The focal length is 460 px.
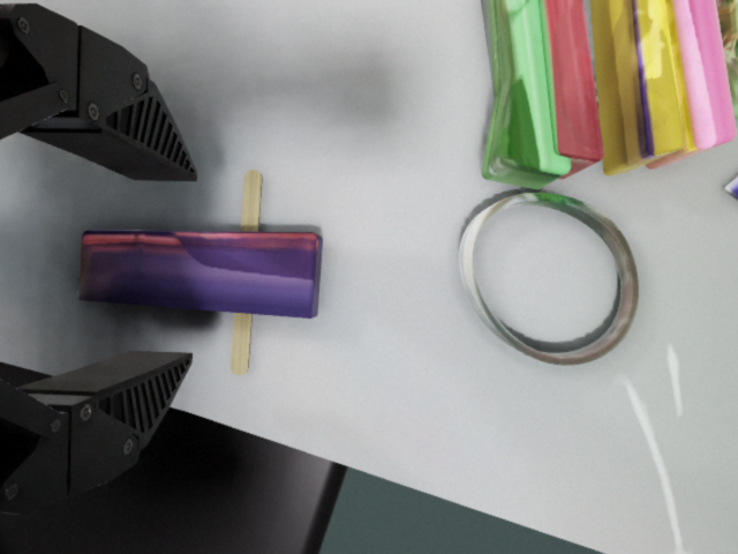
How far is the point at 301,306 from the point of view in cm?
22.1

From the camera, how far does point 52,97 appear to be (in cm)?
10.6

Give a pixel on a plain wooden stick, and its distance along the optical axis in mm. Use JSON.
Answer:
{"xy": [240, 329], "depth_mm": 243}

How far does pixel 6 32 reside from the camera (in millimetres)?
95

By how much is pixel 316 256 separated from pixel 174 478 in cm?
26.7

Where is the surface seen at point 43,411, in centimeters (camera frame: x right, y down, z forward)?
(-7.6, 3.2, 10.5)

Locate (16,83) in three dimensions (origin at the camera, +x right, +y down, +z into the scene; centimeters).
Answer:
(-8.4, -4.6, 10.6)

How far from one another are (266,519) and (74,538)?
16.2cm

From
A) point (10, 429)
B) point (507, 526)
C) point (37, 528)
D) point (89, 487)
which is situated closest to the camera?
point (10, 429)

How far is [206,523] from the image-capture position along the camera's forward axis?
0.37 metres

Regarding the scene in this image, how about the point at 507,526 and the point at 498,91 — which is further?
the point at 507,526

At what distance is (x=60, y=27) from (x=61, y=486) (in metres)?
0.11

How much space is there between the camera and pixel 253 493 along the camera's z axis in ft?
1.22

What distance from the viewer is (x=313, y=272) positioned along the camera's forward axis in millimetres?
221

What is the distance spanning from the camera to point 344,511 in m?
0.69

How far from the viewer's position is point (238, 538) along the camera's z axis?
37.2 cm

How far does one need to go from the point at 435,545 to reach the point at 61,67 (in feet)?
2.48

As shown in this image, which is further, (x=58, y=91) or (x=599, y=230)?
(x=599, y=230)

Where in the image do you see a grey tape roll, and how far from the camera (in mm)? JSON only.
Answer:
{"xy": [579, 210], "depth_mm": 228}
